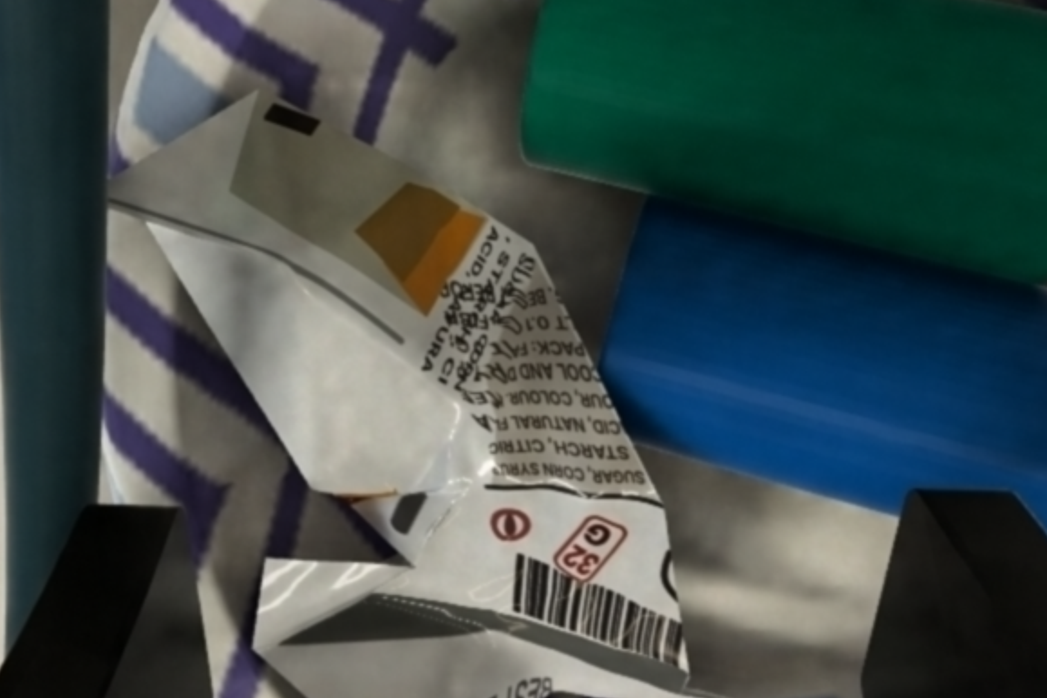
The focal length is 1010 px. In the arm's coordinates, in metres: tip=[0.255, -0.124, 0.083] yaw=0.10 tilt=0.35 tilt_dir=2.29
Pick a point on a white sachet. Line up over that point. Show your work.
White sachet: at (499, 465)
Where the gripper would land: (579, 468)
Gap right in the image: about -0.009 m
Gap up in the image: about 0.000 m
Image right, in the arm's axes = (cos(yaw), sin(yaw)) = (cos(0.10), sin(0.10)) = (0.995, 0.100)
Image up, in the arm's axes = (-sin(yaw), cos(yaw)) = (-0.100, 0.995)
Move = gap right * image right + gap up * image up = -0.009 * (0.995, 0.100) + 0.000 * (-0.100, 0.995) = (-0.009, -0.001) m
Goal = tip + move = (0.255, -0.124) + (-0.009, -0.001) = (0.246, -0.125) m
Length of the move = sqrt((-0.009)^2 + (-0.001)^2) = 0.009 m
Already lined up (within 0.02 m)? 0.009 < 0.02, so yes
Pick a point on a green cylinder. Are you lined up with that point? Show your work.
Green cylinder: at (923, 170)
Where the gripper would land: (579, 468)
Gap right in the image: about 0.033 m
Gap up in the image: about 0.033 m
Image right, in the arm's axes = (cos(yaw), sin(yaw)) = (cos(0.10), sin(0.10)) = (0.995, 0.100)
Image up, in the arm's axes = (-sin(yaw), cos(yaw)) = (-0.100, 0.995)
Move = gap right * image right + gap up * image up = 0.033 * (0.995, 0.100) + 0.033 * (-0.100, 0.995) = (0.030, 0.036) m
Goal = tip + move = (0.255, -0.124) + (0.030, 0.036) = (0.285, -0.088) m
Length of the move = sqrt(0.030^2 + 0.036^2) = 0.047 m
Lined up (within 0.02 m)? 0.047 >= 0.02, so no
